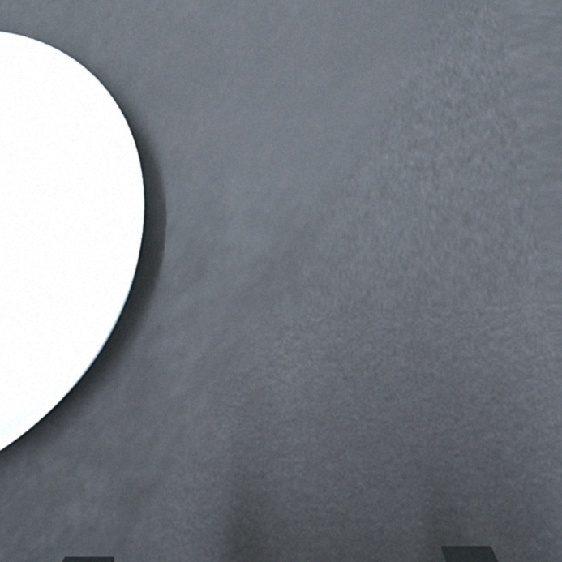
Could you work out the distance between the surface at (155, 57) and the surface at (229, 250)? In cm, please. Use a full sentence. Going straight from the surface at (155, 57) to the surface at (229, 250) covers 10 centimetres.
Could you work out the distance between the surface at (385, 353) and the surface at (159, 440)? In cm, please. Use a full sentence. Going straight from the surface at (385, 353) to the surface at (159, 440) covers 9 centimetres.
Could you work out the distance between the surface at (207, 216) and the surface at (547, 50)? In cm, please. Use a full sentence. Going straight from the surface at (207, 216) to the surface at (547, 50) covers 15 centimetres.
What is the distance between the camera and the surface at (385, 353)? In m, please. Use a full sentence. Looking through the camera, the surface at (385, 353) is about 0.21 metres away.
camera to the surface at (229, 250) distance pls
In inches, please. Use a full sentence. The surface at (229, 250) lies at roughly 9 inches from the camera.
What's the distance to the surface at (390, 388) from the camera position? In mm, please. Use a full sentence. Looking through the camera, the surface at (390, 388) is about 204 millimetres away.
